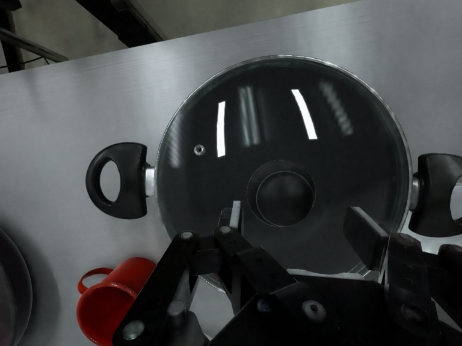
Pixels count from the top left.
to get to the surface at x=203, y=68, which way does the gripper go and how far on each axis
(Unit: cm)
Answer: left by 9.6 cm, up by 12.1 cm, forward by 19.1 cm
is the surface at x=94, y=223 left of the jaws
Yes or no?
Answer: yes
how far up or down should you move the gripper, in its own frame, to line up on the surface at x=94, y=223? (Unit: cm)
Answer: down by 10.6 cm
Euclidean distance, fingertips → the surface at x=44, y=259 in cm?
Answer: 41.9 cm
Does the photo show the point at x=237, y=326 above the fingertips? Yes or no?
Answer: no
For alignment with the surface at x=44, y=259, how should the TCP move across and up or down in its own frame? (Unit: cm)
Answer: left by 35.8 cm, down by 17.0 cm
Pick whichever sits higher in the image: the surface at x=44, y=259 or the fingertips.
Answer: the fingertips
